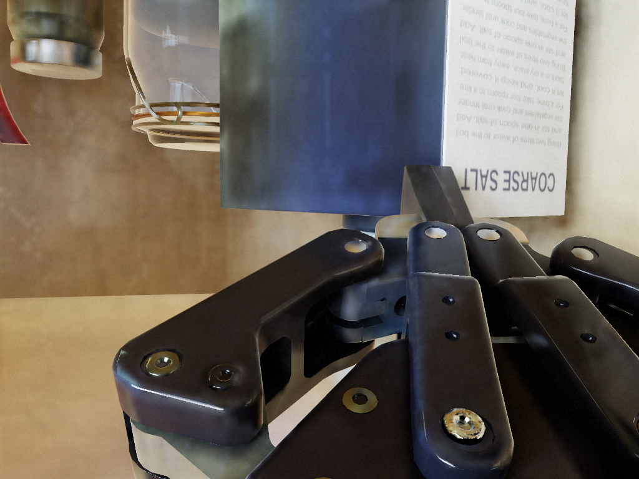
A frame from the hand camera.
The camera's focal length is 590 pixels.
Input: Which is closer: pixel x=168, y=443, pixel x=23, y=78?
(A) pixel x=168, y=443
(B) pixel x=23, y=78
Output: A
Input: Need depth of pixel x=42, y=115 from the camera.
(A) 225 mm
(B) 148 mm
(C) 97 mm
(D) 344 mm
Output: D
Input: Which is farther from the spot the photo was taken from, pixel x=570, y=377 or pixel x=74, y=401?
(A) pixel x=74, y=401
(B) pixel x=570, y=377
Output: A
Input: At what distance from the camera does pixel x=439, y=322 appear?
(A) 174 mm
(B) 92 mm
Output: B
